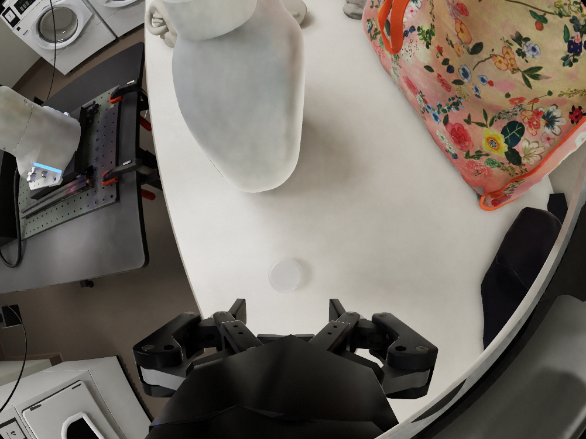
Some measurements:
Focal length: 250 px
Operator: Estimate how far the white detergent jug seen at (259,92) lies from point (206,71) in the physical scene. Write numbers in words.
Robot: Four centimetres
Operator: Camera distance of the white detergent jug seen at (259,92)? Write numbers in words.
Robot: Fifteen centimetres
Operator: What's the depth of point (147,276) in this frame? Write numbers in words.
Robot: One hundred twenty-six centimetres
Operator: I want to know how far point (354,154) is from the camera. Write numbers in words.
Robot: Thirty-six centimetres
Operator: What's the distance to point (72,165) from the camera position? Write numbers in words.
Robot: Thirty-seven centimetres
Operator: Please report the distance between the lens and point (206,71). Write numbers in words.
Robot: Thirteen centimetres
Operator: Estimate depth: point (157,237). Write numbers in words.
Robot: One hundred twenty-eight centimetres
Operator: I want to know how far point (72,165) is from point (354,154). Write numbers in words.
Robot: Fifty-six centimetres
